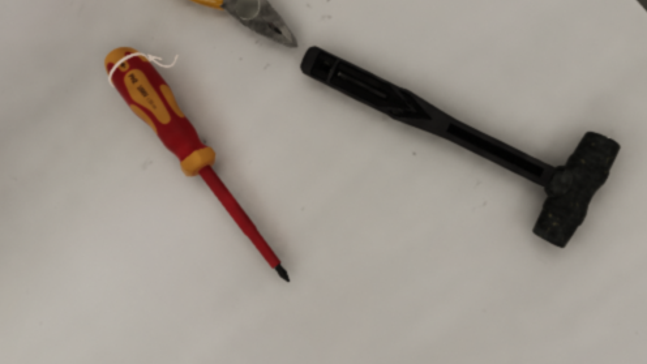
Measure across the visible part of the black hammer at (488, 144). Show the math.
Physical size ≈ 20.4 cm
Opposite edges: (305, 53), (592, 196)
Size in pixels = √((592 - 305)² + (196 - 53)²) = 321 px
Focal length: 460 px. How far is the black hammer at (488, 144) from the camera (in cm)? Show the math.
Depth = focal length × physical size / size in pixels = 460 × 20.4 / 321 = 29.2 cm
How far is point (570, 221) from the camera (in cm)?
27.7
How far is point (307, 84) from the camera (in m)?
0.33
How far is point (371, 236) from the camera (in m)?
0.32
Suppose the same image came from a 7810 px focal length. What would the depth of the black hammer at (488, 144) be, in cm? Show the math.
Depth = focal length × physical size / size in pixels = 7810 × 20.4 / 321 = 496.3 cm
